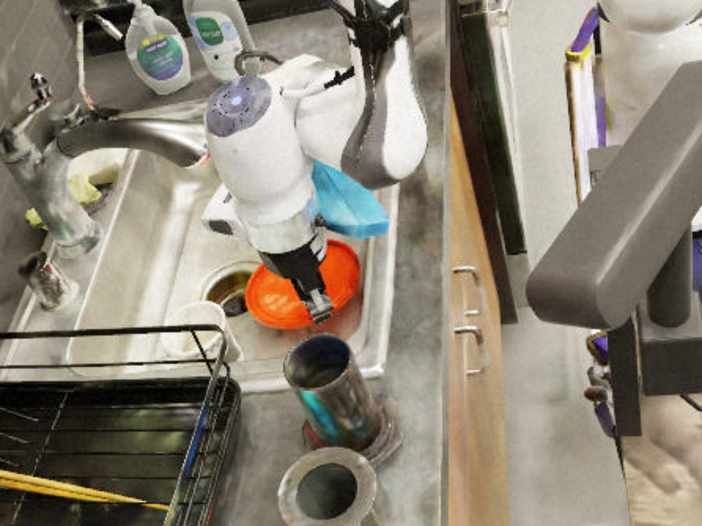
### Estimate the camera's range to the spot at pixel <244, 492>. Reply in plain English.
The camera is separated from the spot at pixel <244, 492> by 902 mm.

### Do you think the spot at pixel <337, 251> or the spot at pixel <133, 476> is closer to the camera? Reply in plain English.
In the depth comparison of the spot at pixel <337, 251> and the spot at pixel <133, 476>, the closer one is the spot at pixel <133, 476>.

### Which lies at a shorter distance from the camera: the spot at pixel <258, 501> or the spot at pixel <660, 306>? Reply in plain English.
For the spot at pixel <258, 501> versus the spot at pixel <660, 306>, closer to the camera is the spot at pixel <660, 306>.

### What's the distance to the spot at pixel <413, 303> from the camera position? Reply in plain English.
The range from the camera to the spot at pixel <413, 303> is 1013 mm.

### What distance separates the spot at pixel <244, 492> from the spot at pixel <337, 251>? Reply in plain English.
A string stretched from the spot at pixel <244, 492> to the spot at pixel <337, 251> would measure 420 mm.

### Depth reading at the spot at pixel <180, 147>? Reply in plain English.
The distance between the lens and the spot at pixel <180, 147> is 1010 mm.

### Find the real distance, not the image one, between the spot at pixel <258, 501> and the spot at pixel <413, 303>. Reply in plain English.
The distance from the spot at pixel <258, 501> to the spot at pixel <413, 303> is 273 mm.

